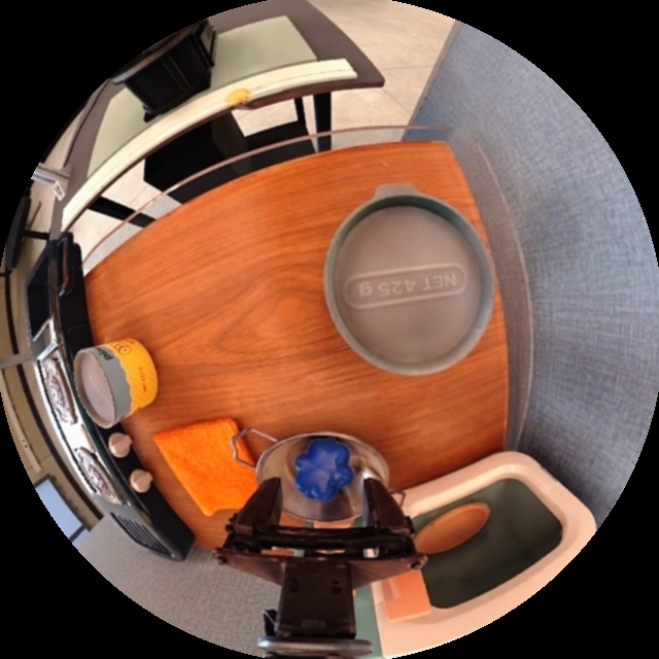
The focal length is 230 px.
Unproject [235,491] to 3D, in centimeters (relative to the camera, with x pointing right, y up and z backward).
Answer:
(-8.8, -15.2, -16.6)

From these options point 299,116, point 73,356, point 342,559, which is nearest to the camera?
point 342,559

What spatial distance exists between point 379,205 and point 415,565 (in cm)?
15.3

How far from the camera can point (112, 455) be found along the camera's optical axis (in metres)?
0.137

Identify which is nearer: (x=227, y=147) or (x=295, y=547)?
(x=295, y=547)

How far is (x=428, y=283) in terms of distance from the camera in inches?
3.10

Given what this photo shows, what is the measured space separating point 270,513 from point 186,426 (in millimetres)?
118

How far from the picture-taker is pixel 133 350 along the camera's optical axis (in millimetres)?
143

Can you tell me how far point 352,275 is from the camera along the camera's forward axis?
0.079 metres

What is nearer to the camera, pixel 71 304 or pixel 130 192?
pixel 71 304

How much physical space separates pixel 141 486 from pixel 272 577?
19.6 cm

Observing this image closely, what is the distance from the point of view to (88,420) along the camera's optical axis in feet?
0.412

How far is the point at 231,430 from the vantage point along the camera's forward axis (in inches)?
6.21

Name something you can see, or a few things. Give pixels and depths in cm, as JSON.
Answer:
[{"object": "black toy stove", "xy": [70, 328], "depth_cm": 12.5}, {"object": "blue fruit", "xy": [328, 461], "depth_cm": 13.8}]

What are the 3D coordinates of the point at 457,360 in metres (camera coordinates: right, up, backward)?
(0.046, -0.011, -0.074)

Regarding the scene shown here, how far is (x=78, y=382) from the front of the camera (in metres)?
0.109

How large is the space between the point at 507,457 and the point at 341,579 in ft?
0.639

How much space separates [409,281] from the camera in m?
0.079
